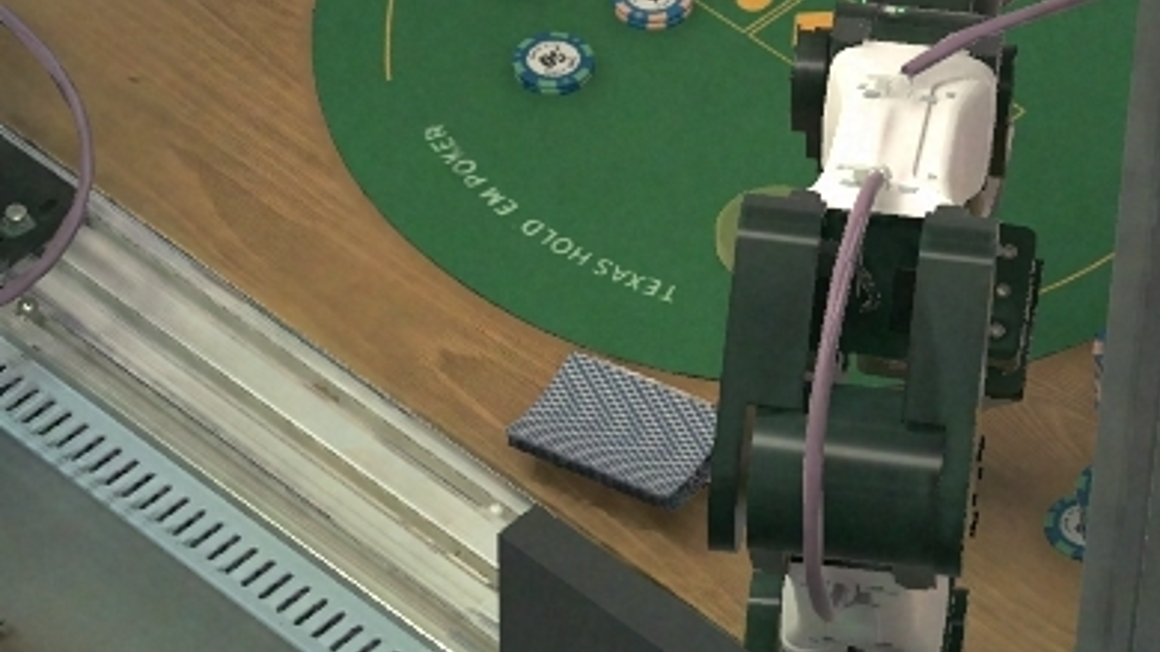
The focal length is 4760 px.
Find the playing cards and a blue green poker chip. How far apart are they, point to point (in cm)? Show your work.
Playing cards: at (667, 448), depth ≈ 209.5 cm
Blue green poker chip: at (563, 55), depth ≈ 231.2 cm
Difference across the image ≈ 19.4 cm
Depth difference = 231.2 - 209.5 = 21.7 cm
Distance = sqrt(difference across the image^2 + depth difference^2) = sqrt(19.4^2 + 21.7^2) = 29.1 cm
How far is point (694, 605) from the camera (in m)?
2.078
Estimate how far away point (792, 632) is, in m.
1.854
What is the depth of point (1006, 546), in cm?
210.6
